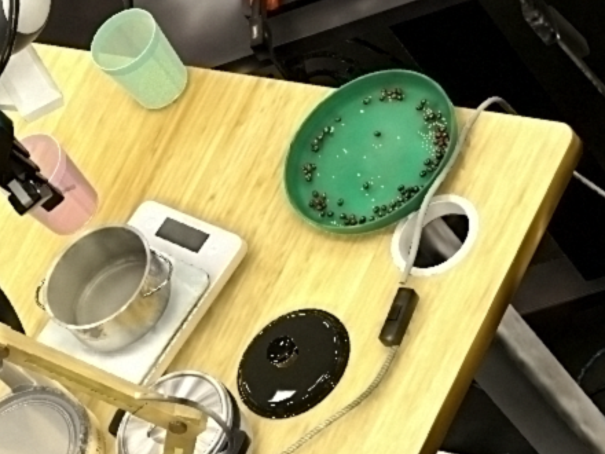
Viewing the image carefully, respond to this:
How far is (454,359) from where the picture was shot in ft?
12.251

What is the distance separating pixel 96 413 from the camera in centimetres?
391.6

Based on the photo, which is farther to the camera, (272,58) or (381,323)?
(272,58)

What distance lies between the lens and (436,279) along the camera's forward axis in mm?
3798

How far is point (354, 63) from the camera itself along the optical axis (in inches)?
170.28

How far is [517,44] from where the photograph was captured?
5044 mm

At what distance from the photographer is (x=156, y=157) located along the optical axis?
4070 millimetres

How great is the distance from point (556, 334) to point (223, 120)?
32.83 inches

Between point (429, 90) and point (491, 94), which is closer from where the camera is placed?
point (429, 90)

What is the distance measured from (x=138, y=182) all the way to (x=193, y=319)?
0.716 feet

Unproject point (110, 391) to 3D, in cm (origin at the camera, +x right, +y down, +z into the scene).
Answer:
(-16.7, 14.3, 349.6)

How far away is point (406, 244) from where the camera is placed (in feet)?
12.659

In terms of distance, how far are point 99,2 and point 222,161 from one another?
147.4cm

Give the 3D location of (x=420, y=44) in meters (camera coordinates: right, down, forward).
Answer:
(0.125, -0.194, 4.291)

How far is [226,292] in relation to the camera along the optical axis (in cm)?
392.1

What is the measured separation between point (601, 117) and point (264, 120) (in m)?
0.973

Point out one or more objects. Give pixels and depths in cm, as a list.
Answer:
- black round disc [279, 387]: 380.0 cm
- green plate [340, 158]: 394.1 cm
- silver metal container [83, 281]: 396.7 cm
